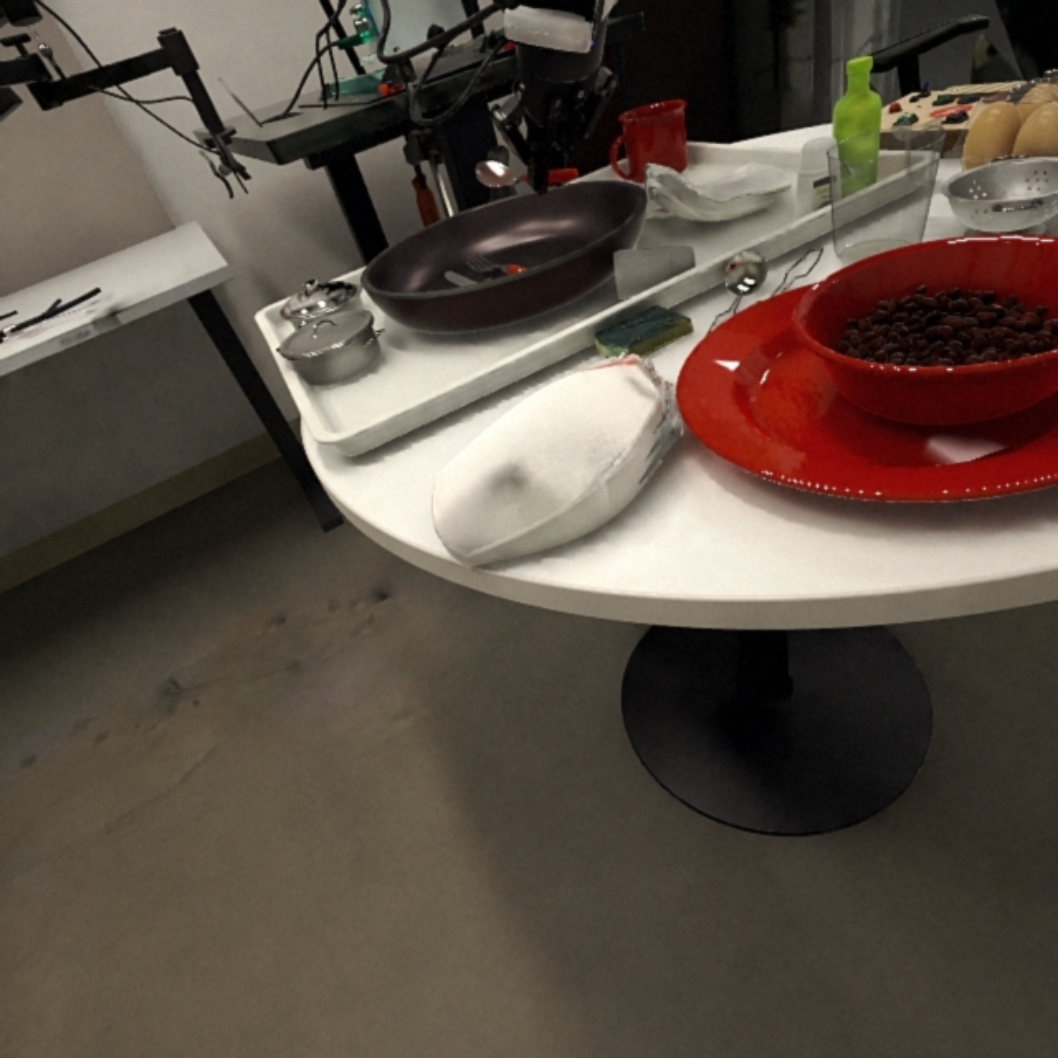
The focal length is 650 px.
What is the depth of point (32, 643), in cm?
177.3
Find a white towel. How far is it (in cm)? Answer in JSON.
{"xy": [757, 177], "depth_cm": 71.5}
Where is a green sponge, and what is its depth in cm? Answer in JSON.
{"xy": [620, 338], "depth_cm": 52.5}
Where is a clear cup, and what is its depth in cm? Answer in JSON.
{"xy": [886, 171], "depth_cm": 48.5}
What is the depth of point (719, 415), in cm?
40.0
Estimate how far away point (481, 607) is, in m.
1.42
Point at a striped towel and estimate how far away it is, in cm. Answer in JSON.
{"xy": [531, 457], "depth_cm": 37.1}
